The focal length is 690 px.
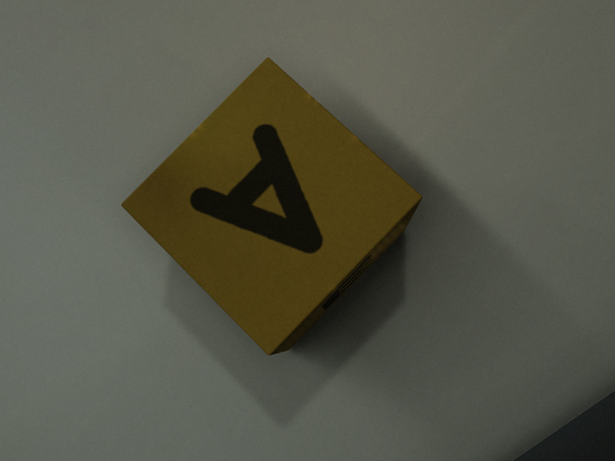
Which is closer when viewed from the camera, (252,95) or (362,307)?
(252,95)

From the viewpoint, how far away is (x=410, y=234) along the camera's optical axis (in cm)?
20.3

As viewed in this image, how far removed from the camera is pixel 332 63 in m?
0.212

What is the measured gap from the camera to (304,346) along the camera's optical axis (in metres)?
0.200

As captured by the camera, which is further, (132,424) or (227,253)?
(132,424)

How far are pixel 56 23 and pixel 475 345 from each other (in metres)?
0.164

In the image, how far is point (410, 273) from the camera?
0.202 m

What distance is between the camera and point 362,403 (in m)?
0.197

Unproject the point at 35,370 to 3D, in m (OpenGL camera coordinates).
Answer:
(-0.081, -0.042, -0.204)

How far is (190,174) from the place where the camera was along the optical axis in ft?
0.521

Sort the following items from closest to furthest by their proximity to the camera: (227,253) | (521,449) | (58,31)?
(227,253) → (521,449) → (58,31)

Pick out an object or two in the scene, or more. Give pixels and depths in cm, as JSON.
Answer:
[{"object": "yellow block", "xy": [257, 188], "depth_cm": 15.7}]

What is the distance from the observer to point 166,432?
0.199m

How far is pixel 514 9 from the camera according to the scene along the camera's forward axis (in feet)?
0.693

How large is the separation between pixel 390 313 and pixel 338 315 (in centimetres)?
1.5

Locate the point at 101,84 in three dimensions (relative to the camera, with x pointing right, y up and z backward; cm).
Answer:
(-6.6, 4.6, -21.6)

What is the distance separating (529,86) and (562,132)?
0.017 meters

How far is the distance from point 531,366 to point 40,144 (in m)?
0.162
